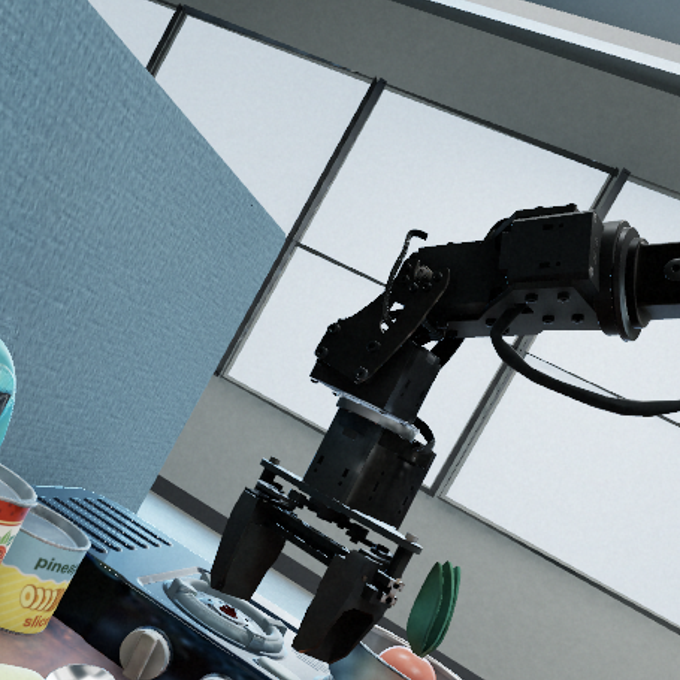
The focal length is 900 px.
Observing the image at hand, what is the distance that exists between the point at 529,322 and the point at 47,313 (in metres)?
0.30

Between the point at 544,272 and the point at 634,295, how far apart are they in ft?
0.12

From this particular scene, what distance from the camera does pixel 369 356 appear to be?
40.4 cm

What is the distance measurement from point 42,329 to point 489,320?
0.29 meters

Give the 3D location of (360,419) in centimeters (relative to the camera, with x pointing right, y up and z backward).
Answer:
(0.8, -3.6, -40.7)

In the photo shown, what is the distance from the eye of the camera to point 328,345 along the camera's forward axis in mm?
416

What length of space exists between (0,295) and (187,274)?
215 millimetres

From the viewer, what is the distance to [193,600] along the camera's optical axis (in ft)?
1.73

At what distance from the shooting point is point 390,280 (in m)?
0.40

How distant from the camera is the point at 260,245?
0.79 m

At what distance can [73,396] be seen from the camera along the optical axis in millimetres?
615

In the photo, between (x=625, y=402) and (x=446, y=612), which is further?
(x=446, y=612)

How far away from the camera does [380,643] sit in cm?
56.8

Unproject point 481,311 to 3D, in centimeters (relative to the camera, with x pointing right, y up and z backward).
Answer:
(5.9, 1.1, -40.0)

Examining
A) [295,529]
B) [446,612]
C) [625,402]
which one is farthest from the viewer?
[446,612]

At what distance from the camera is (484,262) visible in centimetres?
39.9

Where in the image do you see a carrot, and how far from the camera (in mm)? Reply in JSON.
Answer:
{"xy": [428, 612], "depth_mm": 508}
